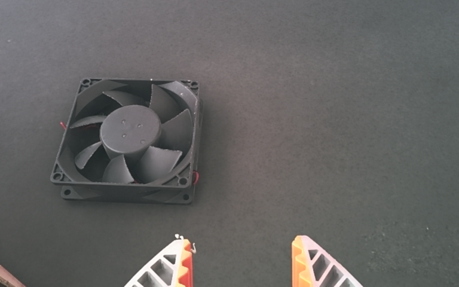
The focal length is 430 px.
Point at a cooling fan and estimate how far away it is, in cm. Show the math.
Pixel: (124, 133)
Edges: (62, 137), (199, 143)
Apparent span = √((199 - 62)² + (143 - 137)²) = 137 px
True span ≈ 9.5 cm
Depth = focal length · true span / apparent span = 430 · 9.5 / 137 = 29.8 cm
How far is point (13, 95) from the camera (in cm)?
35.6
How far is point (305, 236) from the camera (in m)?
0.099
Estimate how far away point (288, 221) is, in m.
0.285
